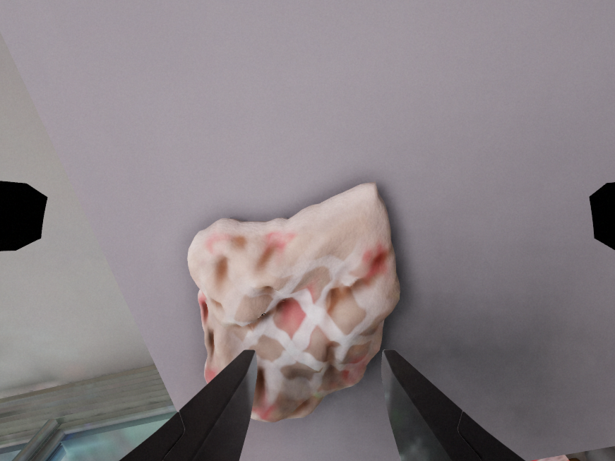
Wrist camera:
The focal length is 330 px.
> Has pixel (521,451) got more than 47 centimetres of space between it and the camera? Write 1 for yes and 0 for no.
0
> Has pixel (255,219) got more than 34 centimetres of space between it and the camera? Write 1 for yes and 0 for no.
0
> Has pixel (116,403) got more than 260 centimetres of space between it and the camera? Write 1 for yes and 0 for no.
0
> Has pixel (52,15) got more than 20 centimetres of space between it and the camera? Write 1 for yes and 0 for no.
0
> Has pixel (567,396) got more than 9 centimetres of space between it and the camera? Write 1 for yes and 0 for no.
1
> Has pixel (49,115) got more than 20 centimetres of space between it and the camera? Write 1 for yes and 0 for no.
0
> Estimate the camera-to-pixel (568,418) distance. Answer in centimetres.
about 18.0 centimetres
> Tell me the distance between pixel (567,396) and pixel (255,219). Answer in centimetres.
about 19.3 centimetres
